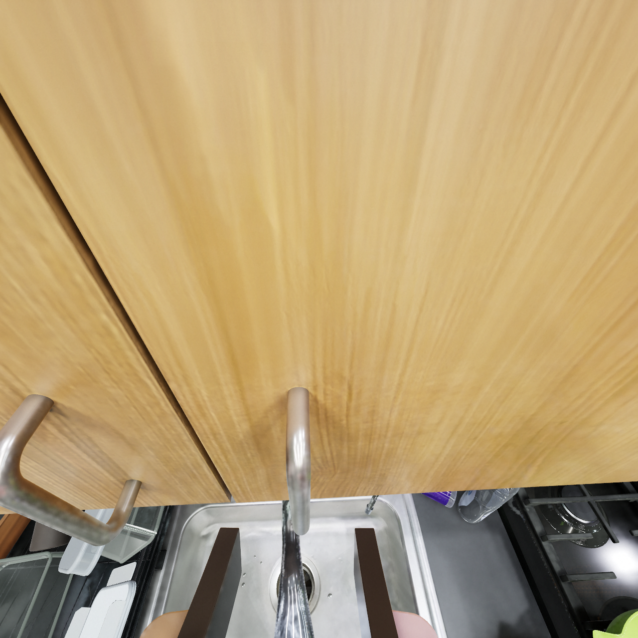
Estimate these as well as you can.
The white lid near (115, 594) is at a depth of 471 millimeters.
In camera coordinates, the surface at (522, 306) has a depth of 101 millimeters.
A straight line from the white lid near (115, 594) to the surface at (634, 559) would be 950 millimeters long.
Of the surface at (305, 522) and the surface at (150, 634), the one with the larger depth is the surface at (305, 522).
